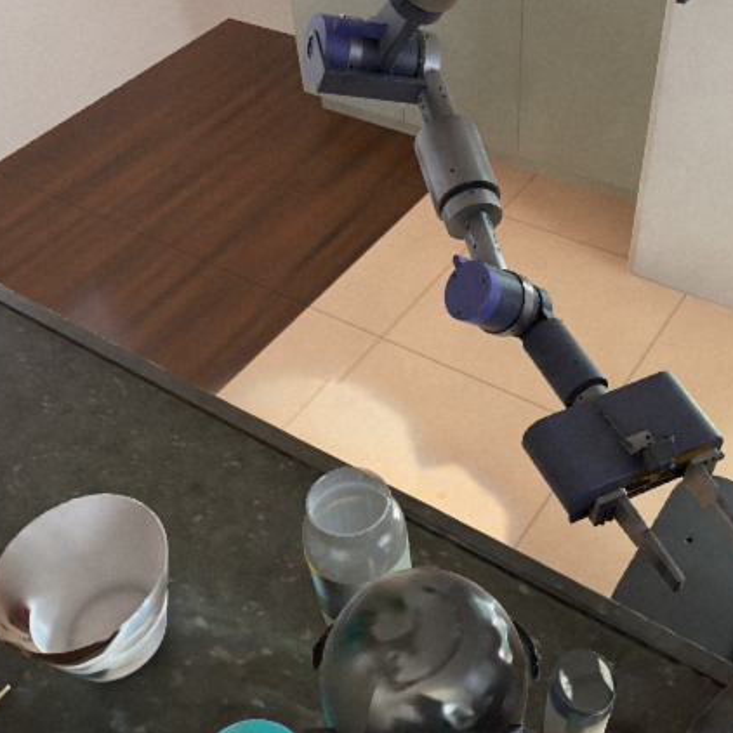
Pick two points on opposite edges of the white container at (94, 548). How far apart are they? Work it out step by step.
Physical size ≈ 16.2 cm
Edges: (74, 673), (79, 498)
Size in pixels = √((79 − 74)² + (673 − 498)²) = 175 px
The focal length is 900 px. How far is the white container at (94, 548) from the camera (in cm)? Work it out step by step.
Depth = focal length × physical size ÷ size in pixels = 900 × 16.2 ÷ 175 = 83.3 cm
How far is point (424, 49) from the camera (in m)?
1.02
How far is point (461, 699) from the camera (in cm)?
47.9
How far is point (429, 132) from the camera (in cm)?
97.2
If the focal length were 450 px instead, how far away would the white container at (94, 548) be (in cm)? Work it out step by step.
Depth = focal length × physical size ÷ size in pixels = 450 × 16.2 ÷ 175 = 41.7 cm
